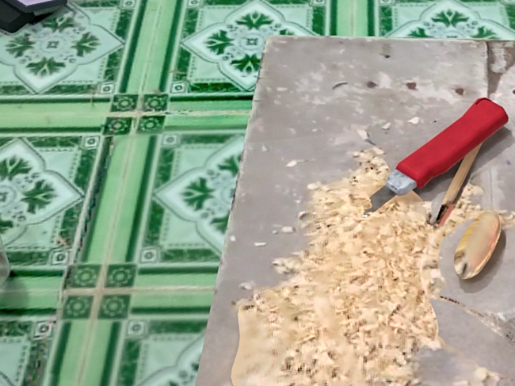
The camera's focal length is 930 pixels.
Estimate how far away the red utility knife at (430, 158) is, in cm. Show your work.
Real size ≈ 3.5 cm
Edge pixels: (421, 146), (442, 173)
Apparent size = sqrt((442 - 421)^2 + (173 - 146)^2) = 34 px
Depth = focal length * real size / apparent size = 930 * 3.5 / 34 = 95.7 cm
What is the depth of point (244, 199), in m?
0.907
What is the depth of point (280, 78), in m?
1.022
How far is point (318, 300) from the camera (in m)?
0.815
